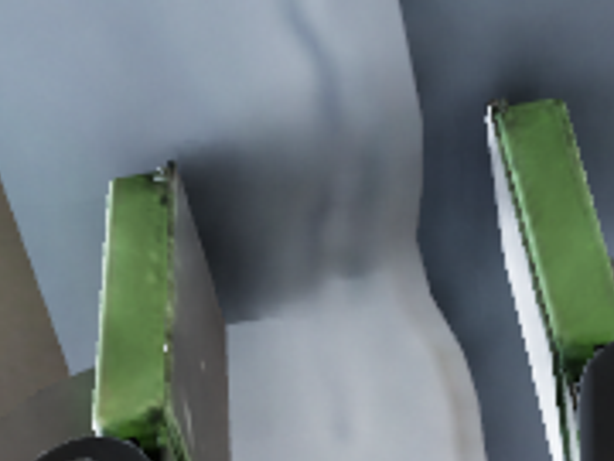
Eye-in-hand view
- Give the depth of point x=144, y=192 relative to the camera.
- 15.5 cm
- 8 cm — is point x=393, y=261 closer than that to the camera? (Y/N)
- N
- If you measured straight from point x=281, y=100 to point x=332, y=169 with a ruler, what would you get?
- 1.0 cm
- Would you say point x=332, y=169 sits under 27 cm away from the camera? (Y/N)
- Y
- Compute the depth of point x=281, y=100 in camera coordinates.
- 15.4 cm
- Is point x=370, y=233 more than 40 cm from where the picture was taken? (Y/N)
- N
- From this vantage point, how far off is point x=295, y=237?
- 16.5 cm
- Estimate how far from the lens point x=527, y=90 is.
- 15.8 cm
